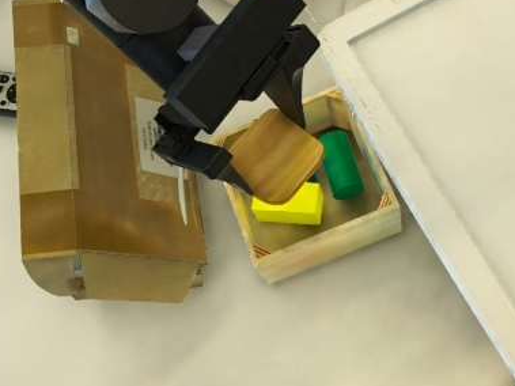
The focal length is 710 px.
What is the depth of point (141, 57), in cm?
44.9
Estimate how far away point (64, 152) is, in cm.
58.6
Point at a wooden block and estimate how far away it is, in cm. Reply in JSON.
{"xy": [271, 147], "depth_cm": 56.6}
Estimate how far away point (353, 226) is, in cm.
58.8
